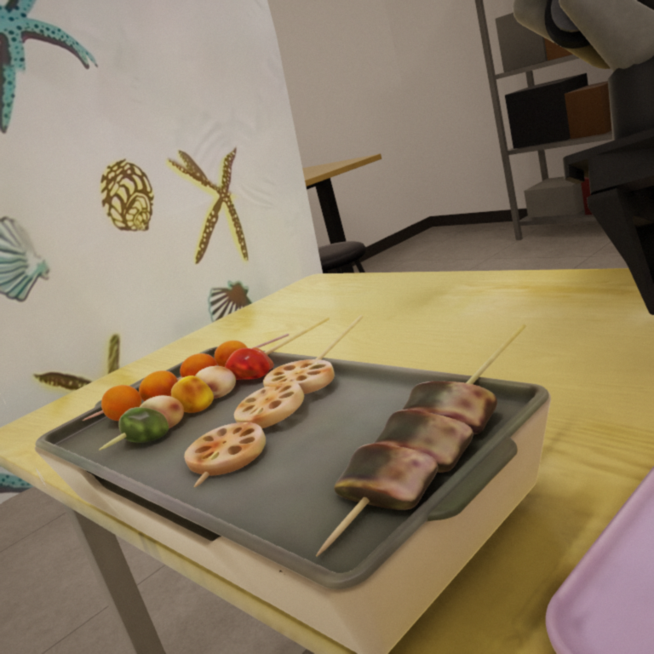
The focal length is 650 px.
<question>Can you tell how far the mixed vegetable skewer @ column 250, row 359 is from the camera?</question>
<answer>around 55.3 cm</answer>
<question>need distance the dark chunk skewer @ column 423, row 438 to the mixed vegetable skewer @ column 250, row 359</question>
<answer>around 22.4 cm</answer>
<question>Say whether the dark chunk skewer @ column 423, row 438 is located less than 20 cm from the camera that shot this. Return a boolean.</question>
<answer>false</answer>
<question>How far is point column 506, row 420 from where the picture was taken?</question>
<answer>around 39.3 cm</answer>
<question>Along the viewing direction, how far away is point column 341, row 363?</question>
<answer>around 52.2 cm</answer>
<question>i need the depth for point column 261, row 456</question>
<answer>around 43.0 cm</answer>
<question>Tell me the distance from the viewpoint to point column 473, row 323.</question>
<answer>around 74.1 cm</answer>
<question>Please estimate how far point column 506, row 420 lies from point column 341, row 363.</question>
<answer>around 16.3 cm</answer>
